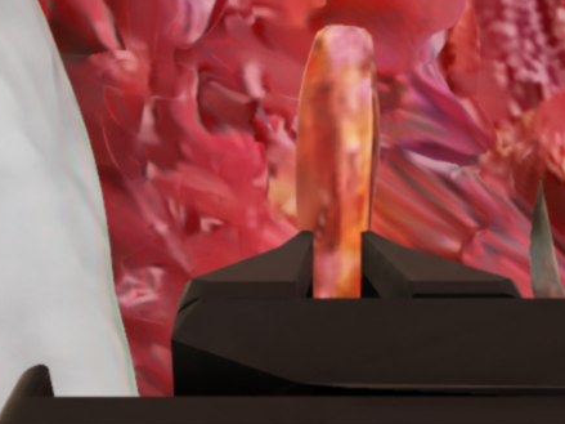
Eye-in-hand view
The mottled orange chili at (324, 115) sits 17.7 centimetres from the camera.
Measured from the camera, pixel (557, 385) is 9.4 centimetres away.
Comparing pixel (200, 311) and pixel (501, 267), the smaller distance from the camera belongs to pixel (200, 311).
As far as I can tell, pixel (326, 374) is 10.3 centimetres from the camera.
Seen from the camera, pixel (153, 43) lies at a depth of 32.5 centimetres.
Pixel (416, 373) lies at roughly 10.0 centimetres from the camera.
The range from the camera to pixel (157, 139) is 35.8 centimetres.
From pixel (501, 267) to the mottled orange chili at (324, 115) it is 14.7 centimetres.
